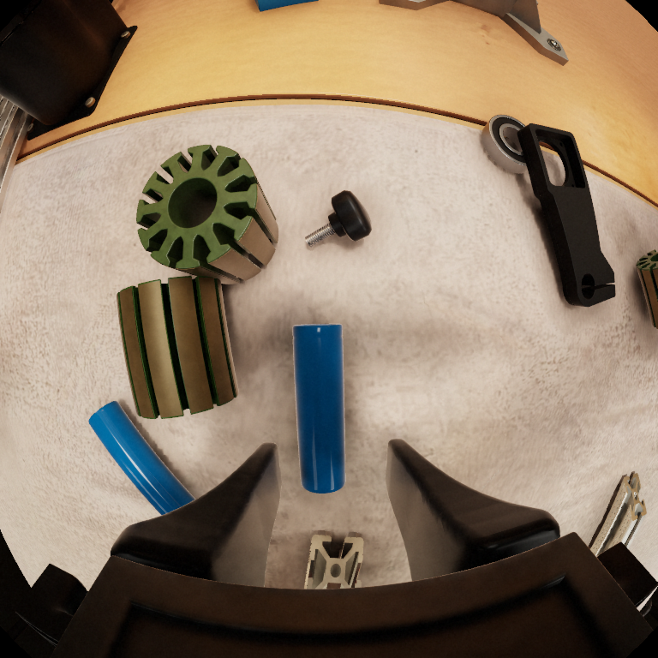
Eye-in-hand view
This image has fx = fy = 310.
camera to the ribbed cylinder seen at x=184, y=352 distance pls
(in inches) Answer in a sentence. The camera is separated from the ribbed cylinder seen at x=184, y=352 by 3.3 inches.
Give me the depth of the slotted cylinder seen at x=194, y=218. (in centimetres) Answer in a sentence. The slotted cylinder seen at x=194, y=218 lies at roughly 9.7 centimetres from the camera.
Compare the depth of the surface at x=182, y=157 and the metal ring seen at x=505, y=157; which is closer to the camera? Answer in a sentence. When the surface at x=182, y=157 and the metal ring seen at x=505, y=157 are compared by distance to the camera, the closer is the surface at x=182, y=157.
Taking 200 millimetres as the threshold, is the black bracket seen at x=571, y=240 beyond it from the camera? no
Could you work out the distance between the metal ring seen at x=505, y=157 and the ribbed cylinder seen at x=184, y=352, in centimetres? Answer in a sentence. Going straight from the metal ring seen at x=505, y=157 to the ribbed cylinder seen at x=184, y=352 covers 15.7 centimetres.
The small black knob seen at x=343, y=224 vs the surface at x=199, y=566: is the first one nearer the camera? no
